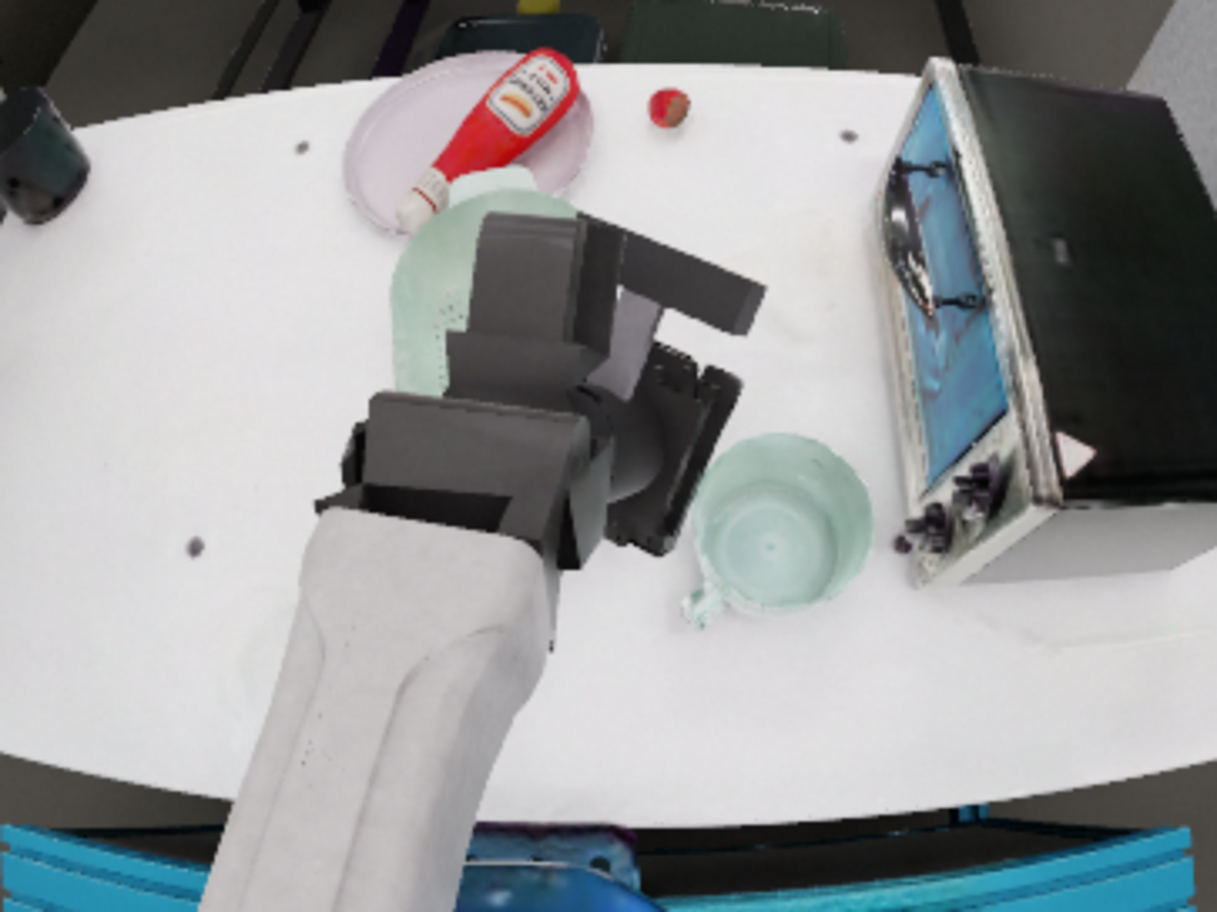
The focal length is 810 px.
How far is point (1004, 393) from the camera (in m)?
0.48
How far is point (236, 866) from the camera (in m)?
0.13
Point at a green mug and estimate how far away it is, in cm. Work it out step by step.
Position in the image: (762, 521)
Edge pixels: (694, 533), (875, 533)
Apparent size = 875 - 694 = 181 px
Real size ≈ 14.0 cm
Distance from the camera = focal length × real size / apparent size = 810 × 14.0 / 181 = 62.7 cm
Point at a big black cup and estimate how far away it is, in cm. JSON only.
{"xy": [45, 186], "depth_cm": 68.0}
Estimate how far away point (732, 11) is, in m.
1.51
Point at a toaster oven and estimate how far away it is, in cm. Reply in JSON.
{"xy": [1034, 370], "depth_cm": 47.5}
